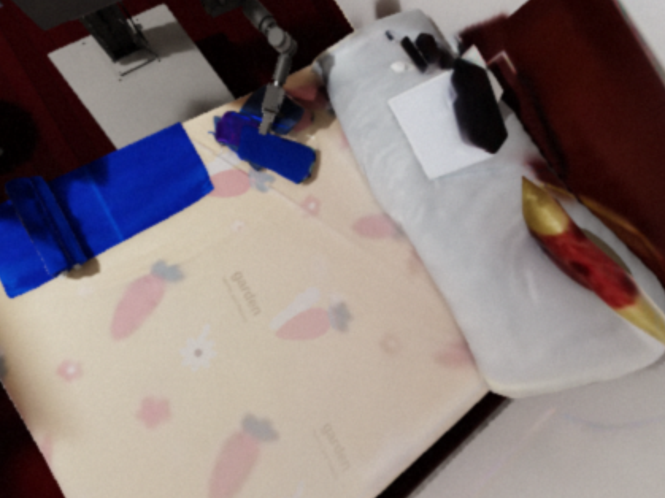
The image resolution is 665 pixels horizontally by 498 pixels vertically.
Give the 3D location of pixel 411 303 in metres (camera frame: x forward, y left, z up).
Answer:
(1.253, -0.316, -0.183)

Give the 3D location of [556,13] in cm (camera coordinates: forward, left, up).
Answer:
(87.2, -74.5, 79.4)

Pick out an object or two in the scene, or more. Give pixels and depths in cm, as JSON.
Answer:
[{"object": "white board", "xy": [430, 143], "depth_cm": 105.3}, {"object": "black case", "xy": [480, 116], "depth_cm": 99.7}, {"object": "grey folded quilt", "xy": [495, 287], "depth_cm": 112.6}, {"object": "bright blue towel", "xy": [99, 203], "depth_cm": 103.0}]

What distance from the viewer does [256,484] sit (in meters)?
1.163

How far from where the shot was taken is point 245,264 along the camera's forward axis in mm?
1124

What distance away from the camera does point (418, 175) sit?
1.081 meters

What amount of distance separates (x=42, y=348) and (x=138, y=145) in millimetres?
698

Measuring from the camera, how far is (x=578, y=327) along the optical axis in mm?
1034

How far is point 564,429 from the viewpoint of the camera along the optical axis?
150.2 centimetres

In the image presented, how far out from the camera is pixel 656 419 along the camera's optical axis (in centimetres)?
131.5

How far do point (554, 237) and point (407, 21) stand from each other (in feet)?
3.297

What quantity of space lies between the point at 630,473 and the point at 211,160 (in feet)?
6.215

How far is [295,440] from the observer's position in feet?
3.888

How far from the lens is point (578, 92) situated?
965mm

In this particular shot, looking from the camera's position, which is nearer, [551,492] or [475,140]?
[475,140]

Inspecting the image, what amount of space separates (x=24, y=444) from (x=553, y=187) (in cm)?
244.2

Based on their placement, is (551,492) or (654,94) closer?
(654,94)
